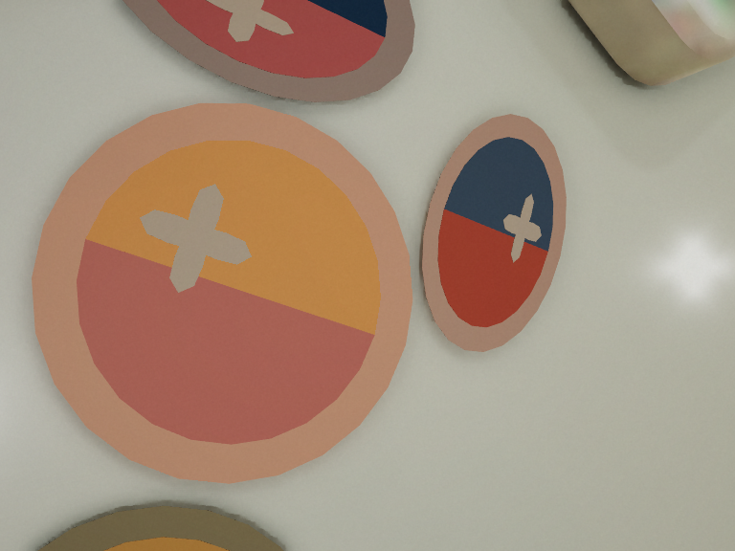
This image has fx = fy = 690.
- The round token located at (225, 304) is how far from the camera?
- Around 125 mm.
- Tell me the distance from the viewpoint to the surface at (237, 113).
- Around 128 mm.
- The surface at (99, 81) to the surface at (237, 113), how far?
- Around 25 mm.
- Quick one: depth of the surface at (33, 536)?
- Around 115 mm.
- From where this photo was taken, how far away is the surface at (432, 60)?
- Around 146 mm.
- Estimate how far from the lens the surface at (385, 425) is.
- Around 138 mm.
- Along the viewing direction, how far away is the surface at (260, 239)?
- Around 128 mm.
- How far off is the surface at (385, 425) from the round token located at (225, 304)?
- Around 40 mm.
